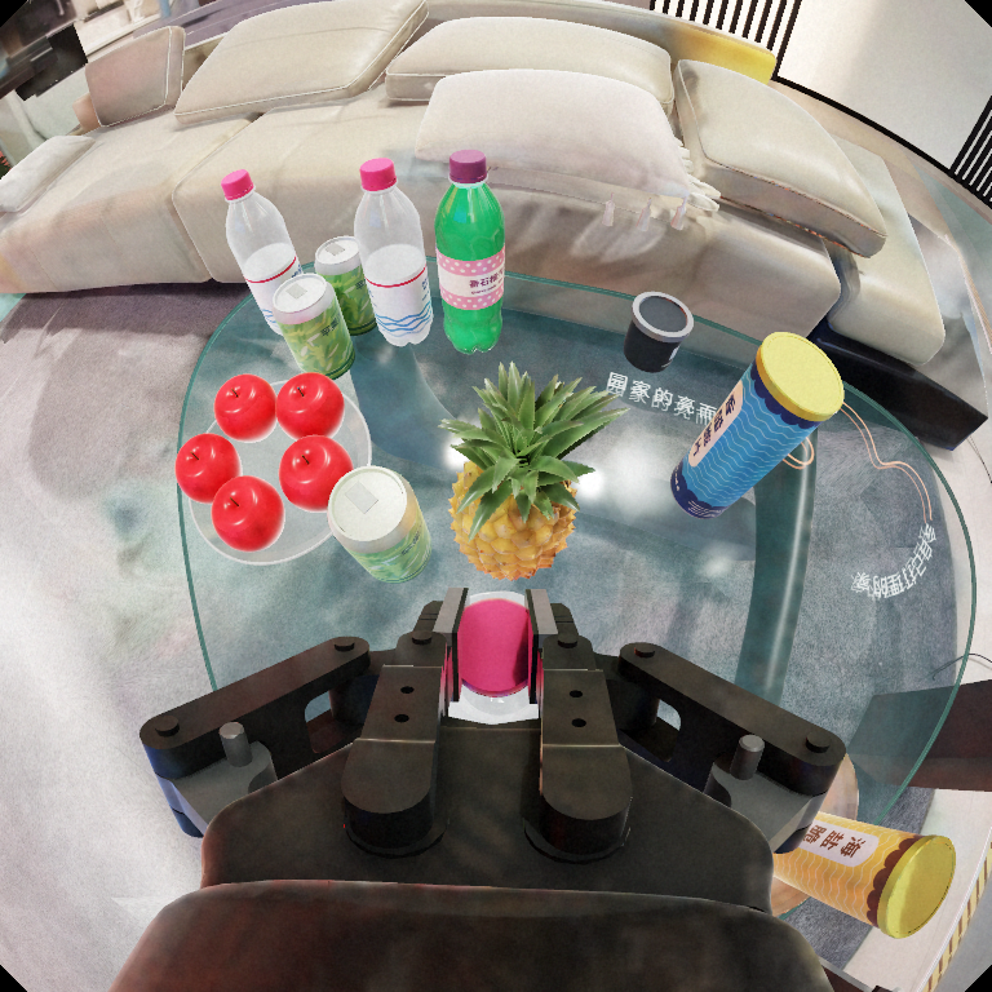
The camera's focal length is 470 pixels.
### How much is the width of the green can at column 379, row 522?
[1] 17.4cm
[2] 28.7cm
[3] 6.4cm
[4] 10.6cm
[3] 6.4cm

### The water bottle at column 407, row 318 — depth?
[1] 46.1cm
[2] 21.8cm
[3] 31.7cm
[1] 46.1cm

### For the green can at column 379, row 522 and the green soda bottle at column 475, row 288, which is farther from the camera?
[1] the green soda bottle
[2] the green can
[1] the green soda bottle

